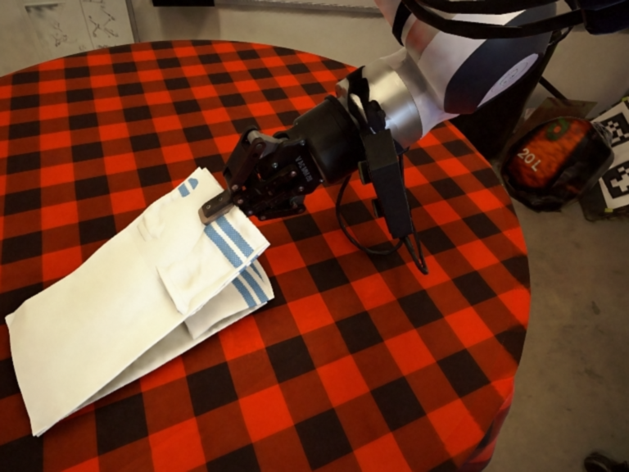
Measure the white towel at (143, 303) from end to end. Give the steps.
True size: about 24.9 cm
Edges: (23, 397), (251, 221)
Size in pixels = sqrt((251 - 23)^2 + (397 - 221)^2) = 288 px
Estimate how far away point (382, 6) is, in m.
0.308
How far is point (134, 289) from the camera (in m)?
0.373
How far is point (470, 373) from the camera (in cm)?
41.0
